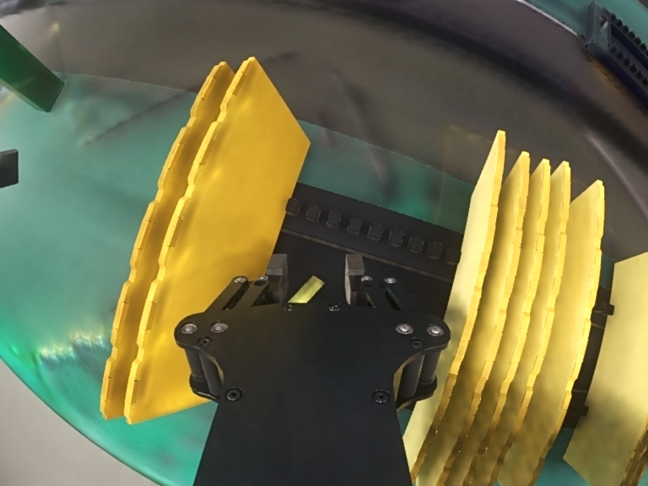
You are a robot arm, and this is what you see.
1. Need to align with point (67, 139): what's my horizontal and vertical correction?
That's 12.4 inches to the left and 3.5 inches up.
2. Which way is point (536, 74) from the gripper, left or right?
Right, as far as I can tell.
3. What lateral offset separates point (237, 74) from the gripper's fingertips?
Around 1.7 inches to the left.
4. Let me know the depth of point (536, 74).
It's roughly 11.9 inches from the lens.
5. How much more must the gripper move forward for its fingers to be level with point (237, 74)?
Roughly 1.3 inches.
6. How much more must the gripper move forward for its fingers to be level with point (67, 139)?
Point (67, 139): 6.8 inches.
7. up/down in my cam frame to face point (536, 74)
Up from the camera's view.
